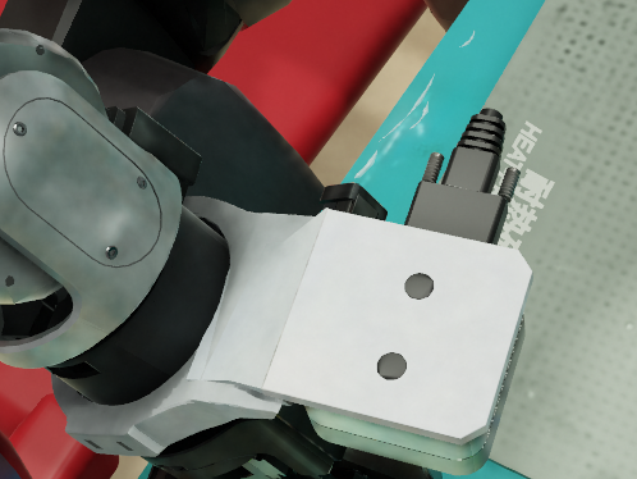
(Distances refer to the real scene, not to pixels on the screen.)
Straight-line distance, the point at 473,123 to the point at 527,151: 16.2 cm.
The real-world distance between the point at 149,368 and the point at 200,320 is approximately 1.6 cm.
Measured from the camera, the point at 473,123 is 39.0 cm away.
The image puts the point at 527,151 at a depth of 55.0 cm.
